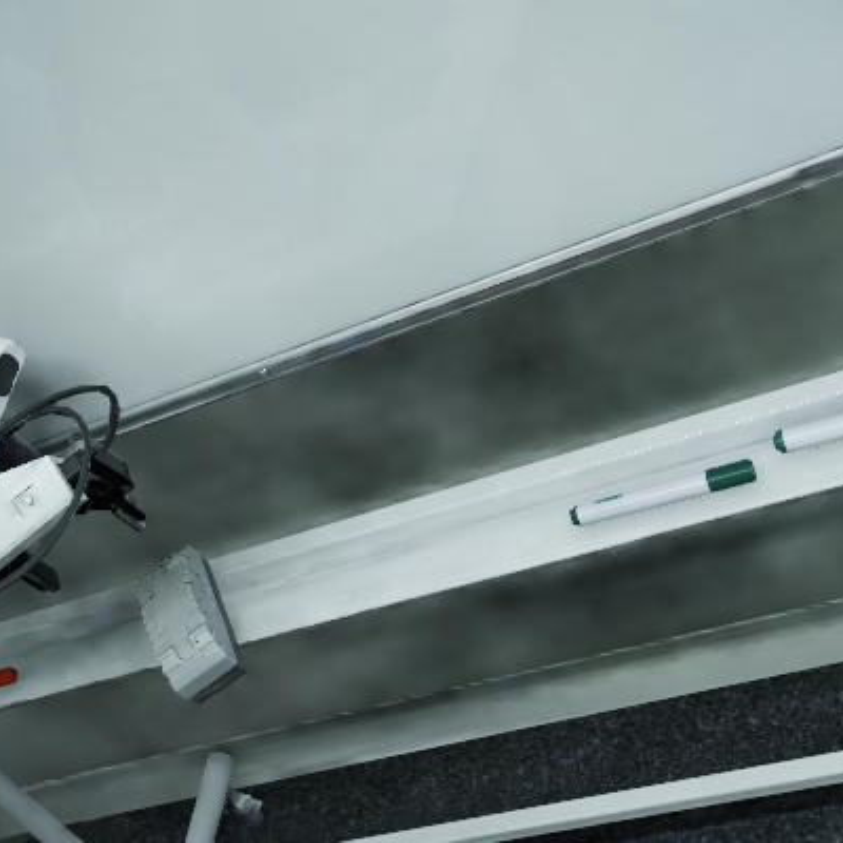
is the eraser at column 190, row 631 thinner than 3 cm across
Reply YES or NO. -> NO
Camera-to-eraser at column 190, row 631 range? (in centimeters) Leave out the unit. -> 112.1
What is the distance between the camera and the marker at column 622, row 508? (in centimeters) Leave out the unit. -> 103.1
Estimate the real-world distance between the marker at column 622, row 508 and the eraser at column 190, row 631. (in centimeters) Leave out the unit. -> 37.0
